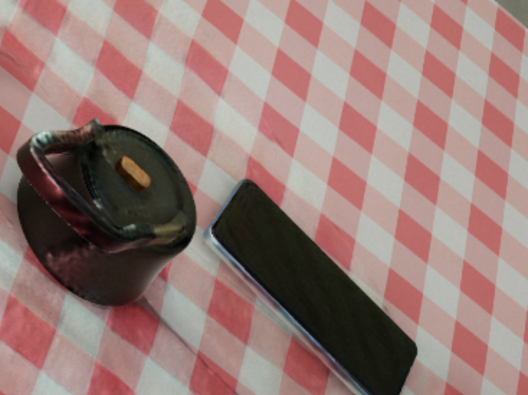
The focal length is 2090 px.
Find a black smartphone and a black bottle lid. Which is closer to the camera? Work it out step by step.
Black smartphone: at (258, 230), depth ~ 127.8 cm
Black bottle lid: at (108, 226), depth ~ 110.1 cm
Compare the depths: 110.1 < 127.8
Closer to the camera: black bottle lid
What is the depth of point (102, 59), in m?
1.29
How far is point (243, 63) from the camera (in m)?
1.39
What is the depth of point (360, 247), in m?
1.35
